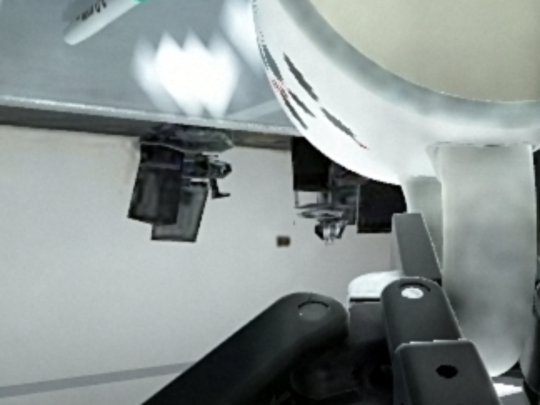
fingers -> the pen located at x=112, y=7: lateral, vertical, depth, in inches? Positive means right and up and forward.
(-4.8, +1.5, +6.2)
